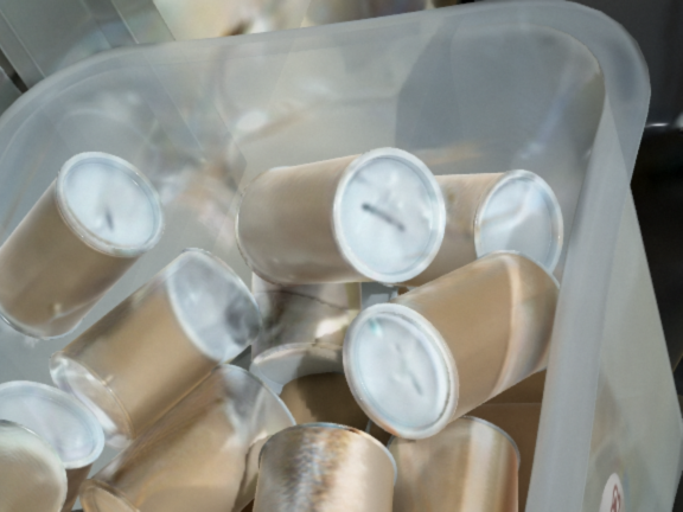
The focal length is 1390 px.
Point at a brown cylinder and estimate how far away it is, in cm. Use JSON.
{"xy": [93, 249], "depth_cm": 71.9}
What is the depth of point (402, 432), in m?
0.638
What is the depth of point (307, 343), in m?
0.739
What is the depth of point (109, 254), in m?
0.719
